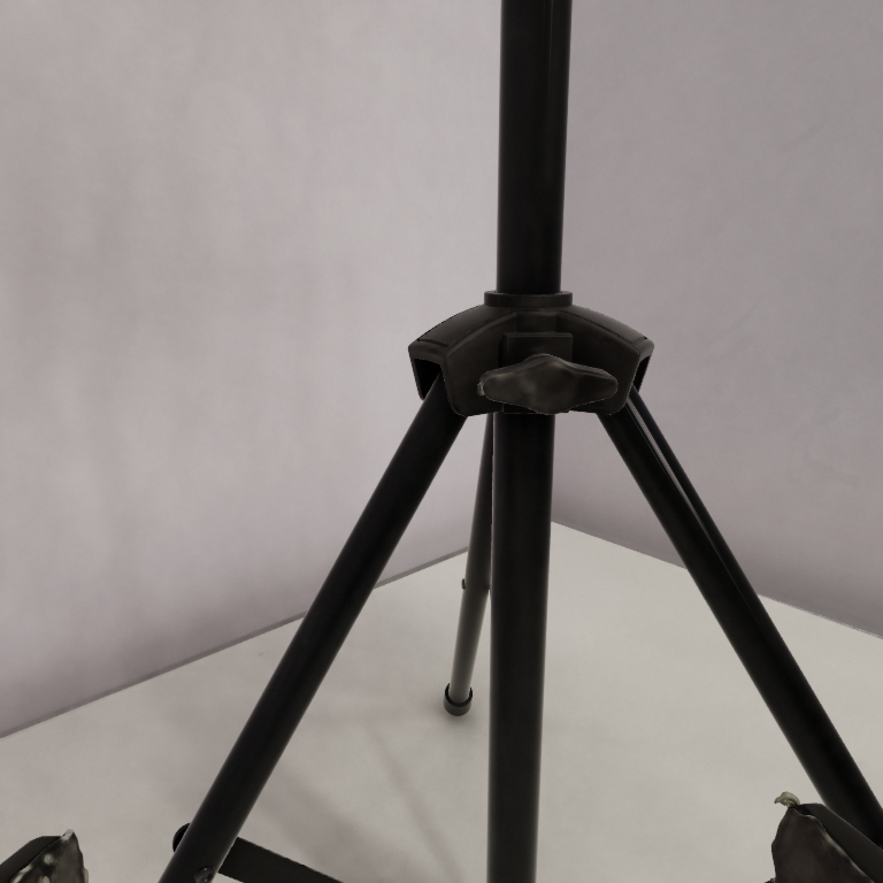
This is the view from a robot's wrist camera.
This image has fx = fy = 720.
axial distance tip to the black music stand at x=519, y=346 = 12 cm.
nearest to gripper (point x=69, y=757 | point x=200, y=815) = Point x=200, y=815.
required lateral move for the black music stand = Right.
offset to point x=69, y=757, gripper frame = Left: 21 cm / down: 25 cm / forward: 26 cm.
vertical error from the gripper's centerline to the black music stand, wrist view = Up: 4 cm.
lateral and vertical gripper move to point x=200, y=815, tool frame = Left: 6 cm / down: 8 cm.
